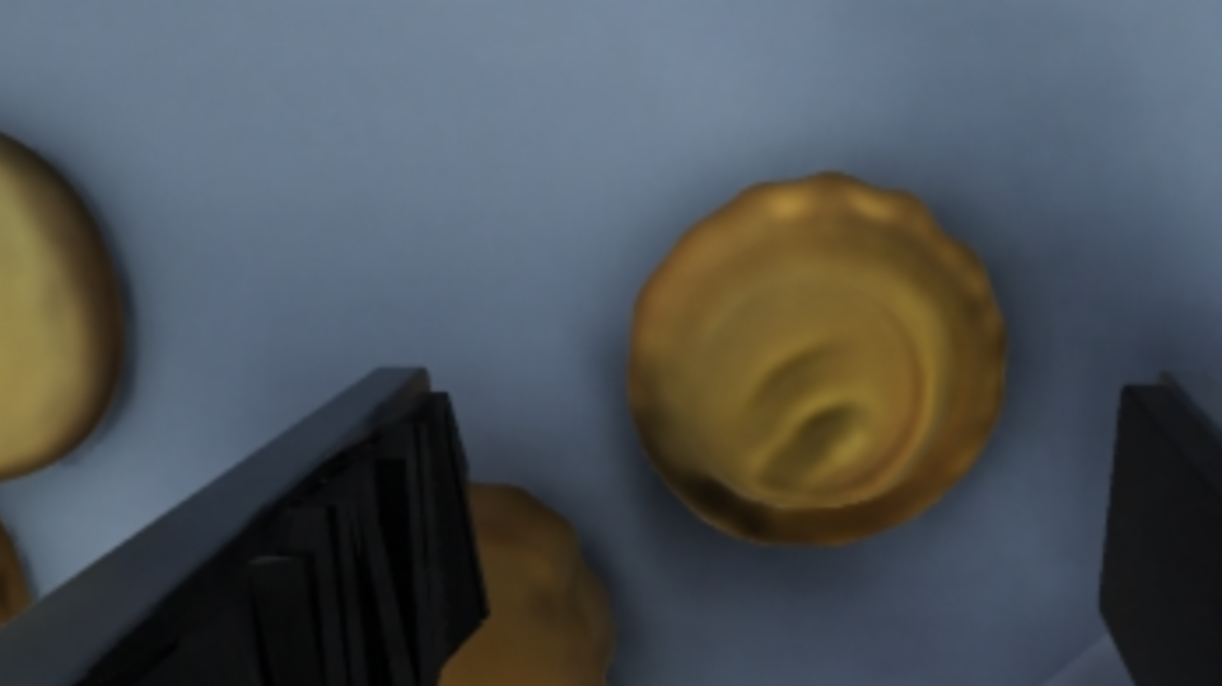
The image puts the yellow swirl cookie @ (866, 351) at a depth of 0.11 m.
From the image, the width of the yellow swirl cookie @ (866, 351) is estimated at 0.04 m.
